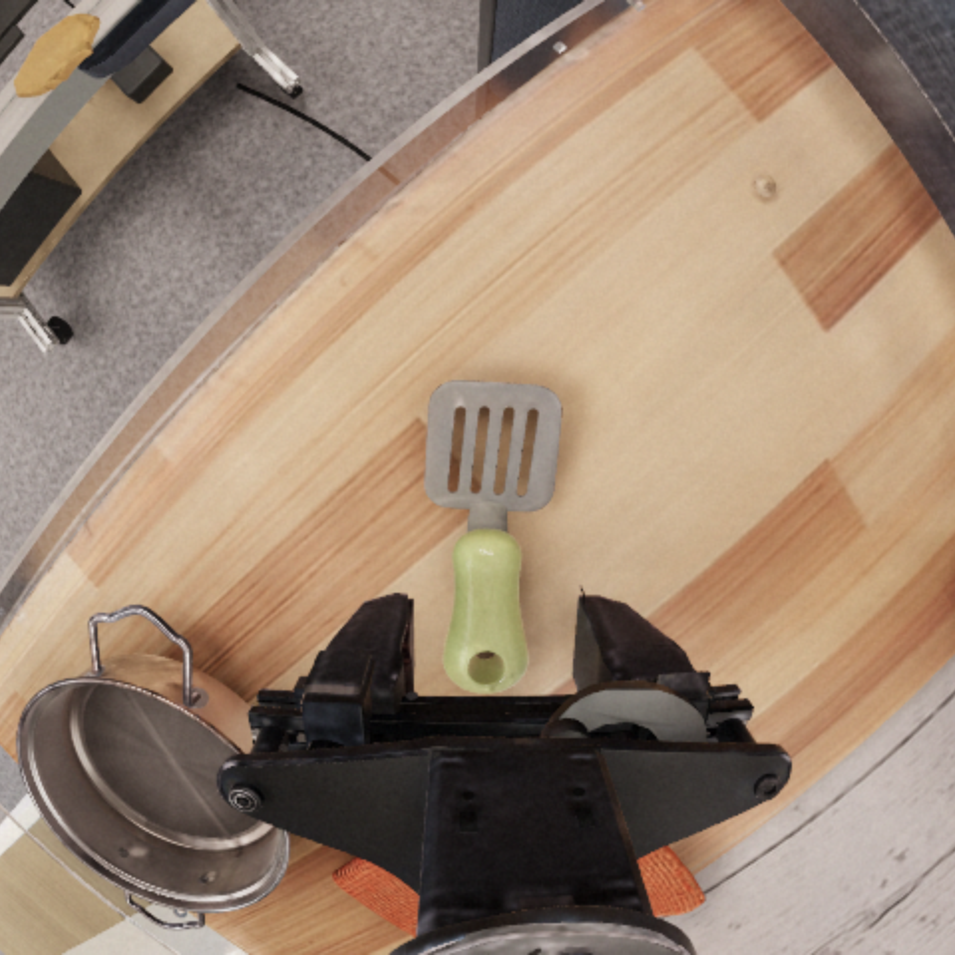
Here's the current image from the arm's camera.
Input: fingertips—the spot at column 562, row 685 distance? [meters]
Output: 0.045 meters
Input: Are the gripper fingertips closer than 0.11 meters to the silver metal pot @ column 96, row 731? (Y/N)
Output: N
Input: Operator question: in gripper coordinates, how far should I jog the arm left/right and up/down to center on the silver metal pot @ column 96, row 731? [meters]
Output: 0.142 meters left, 0.060 meters down
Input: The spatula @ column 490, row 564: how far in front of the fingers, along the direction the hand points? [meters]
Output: 0.007 meters
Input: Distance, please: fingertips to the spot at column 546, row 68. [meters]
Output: 0.153 meters
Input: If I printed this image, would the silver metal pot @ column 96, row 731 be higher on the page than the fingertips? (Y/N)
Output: N
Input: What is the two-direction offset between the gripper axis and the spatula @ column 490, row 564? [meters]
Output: 0.002 meters left, 0.015 meters up
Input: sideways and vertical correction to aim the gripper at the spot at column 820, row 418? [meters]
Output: 0.099 meters right, 0.052 meters up
